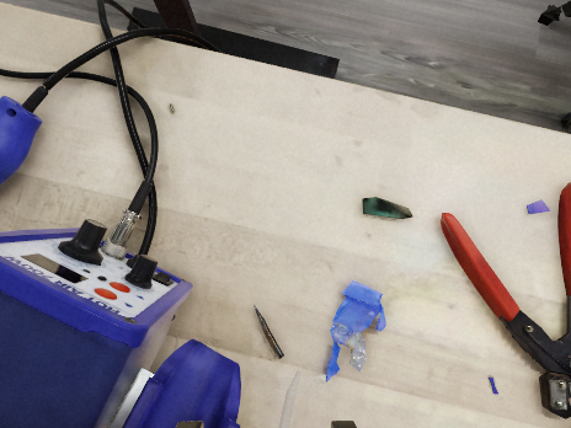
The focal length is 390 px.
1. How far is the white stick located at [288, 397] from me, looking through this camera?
302 mm
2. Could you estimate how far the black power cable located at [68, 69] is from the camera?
272 mm
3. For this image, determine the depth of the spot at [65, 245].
228 mm
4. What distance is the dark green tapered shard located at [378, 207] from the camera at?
311 mm
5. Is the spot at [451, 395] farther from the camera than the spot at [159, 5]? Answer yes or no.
no
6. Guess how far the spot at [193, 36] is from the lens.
342 mm
